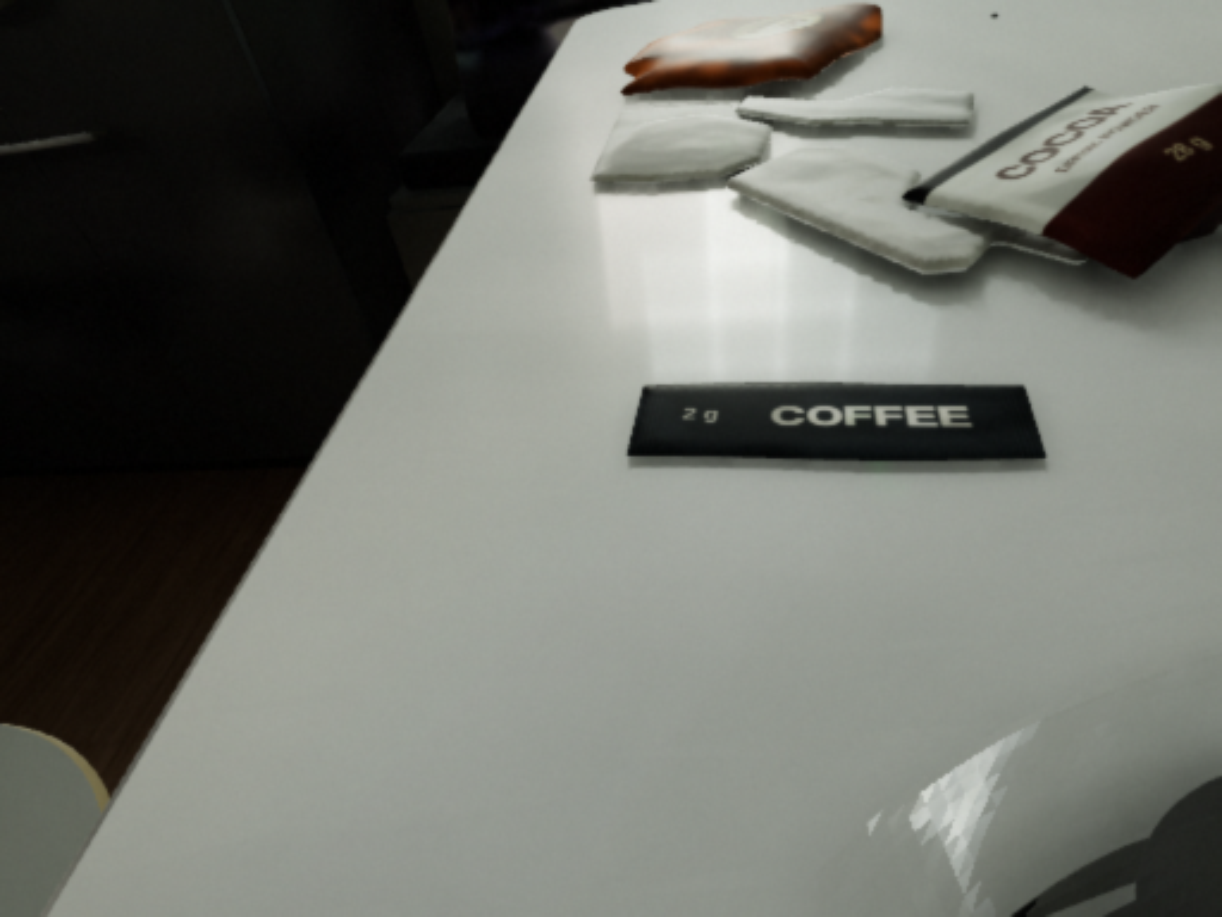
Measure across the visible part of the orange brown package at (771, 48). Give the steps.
Actual span ≈ 18.0 cm
Edges: (623, 67), (882, 35)
Span in the image = √((882 − 623)² + (67 − 35)²) = 261 px
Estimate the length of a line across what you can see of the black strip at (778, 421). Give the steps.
Actual span ≈ 10.6 cm
Edges: (634, 421), (1035, 421)
Span in the image = 1035 − 634 = 401 px
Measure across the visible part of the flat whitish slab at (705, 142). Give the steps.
Actual span ≈ 9.2 cm
Edges: (604, 148), (768, 139)
Span in the image = √((768 − 604)² + (148 − 139)²) = 164 px
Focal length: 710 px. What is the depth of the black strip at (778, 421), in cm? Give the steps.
Distance = focal length × actual span / span in the image = 710 × 10.6 / 401 = 18.8 cm
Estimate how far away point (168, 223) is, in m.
1.028
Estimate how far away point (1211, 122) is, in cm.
24.1
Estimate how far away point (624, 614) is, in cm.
15.9
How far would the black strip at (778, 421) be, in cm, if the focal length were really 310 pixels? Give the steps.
Distance = focal length × actual span / span in the image = 310 × 10.6 / 401 = 8.2 cm
